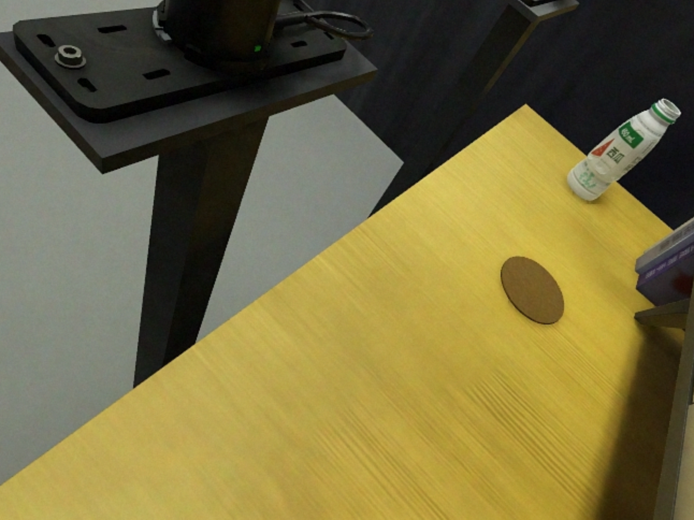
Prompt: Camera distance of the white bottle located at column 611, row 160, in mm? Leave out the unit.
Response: 738

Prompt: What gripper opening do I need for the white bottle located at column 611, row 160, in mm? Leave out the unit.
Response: 63

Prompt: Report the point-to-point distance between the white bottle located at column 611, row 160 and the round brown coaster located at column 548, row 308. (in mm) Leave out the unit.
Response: 302

